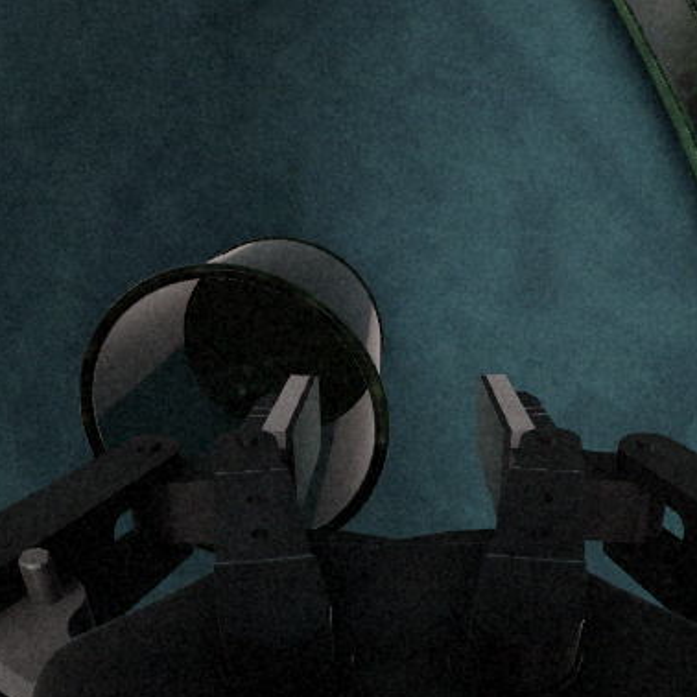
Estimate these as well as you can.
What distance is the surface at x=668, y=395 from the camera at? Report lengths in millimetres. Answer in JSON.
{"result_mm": 251}
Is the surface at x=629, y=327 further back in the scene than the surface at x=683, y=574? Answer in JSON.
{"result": true}
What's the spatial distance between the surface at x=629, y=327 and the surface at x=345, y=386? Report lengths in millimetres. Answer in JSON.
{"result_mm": 125}
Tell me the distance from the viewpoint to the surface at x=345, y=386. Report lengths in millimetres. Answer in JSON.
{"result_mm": 256}
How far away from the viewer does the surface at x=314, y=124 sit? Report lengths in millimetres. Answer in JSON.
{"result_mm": 228}
